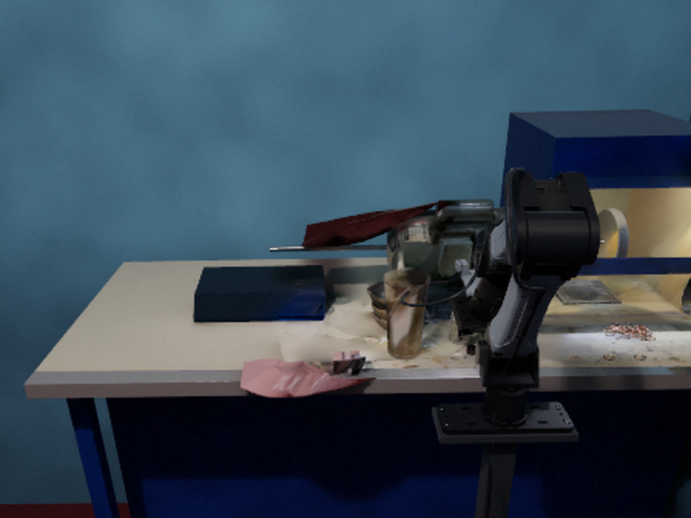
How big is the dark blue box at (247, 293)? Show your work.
Real size ≈ 28.3 cm
Edges: (194, 293), (325, 293)
Size in the image = 325 - 194 = 131 px
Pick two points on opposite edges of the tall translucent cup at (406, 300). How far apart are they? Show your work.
Real size ≈ 17.2 cm
Edges: (406, 268), (406, 358)
Size in the image = 358 - 268 = 90 px
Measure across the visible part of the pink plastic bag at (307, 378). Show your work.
Real size ≈ 24.2 cm
Edges: (242, 378), (375, 378)
Size in the image = 375 - 242 = 133 px
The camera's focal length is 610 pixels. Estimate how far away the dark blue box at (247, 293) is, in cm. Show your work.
Depth = focal length * real size / size in the image = 610 * 28.3 / 131 = 131.8 cm
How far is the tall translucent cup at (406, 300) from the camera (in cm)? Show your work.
Depth = focal length * real size / size in the image = 610 * 17.2 / 90 = 116.6 cm
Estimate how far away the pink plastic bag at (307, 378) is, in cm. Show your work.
Depth = focal length * real size / size in the image = 610 * 24.2 / 133 = 111.0 cm
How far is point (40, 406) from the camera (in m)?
1.95
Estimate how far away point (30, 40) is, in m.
1.48
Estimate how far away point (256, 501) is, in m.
1.58
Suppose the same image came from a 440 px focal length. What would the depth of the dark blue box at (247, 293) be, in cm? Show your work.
Depth = focal length * real size / size in the image = 440 * 28.3 / 131 = 95.1 cm
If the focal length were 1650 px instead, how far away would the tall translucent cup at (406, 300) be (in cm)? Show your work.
Depth = focal length * real size / size in the image = 1650 * 17.2 / 90 = 315.3 cm
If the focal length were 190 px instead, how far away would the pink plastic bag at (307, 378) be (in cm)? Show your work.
Depth = focal length * real size / size in the image = 190 * 24.2 / 133 = 34.6 cm
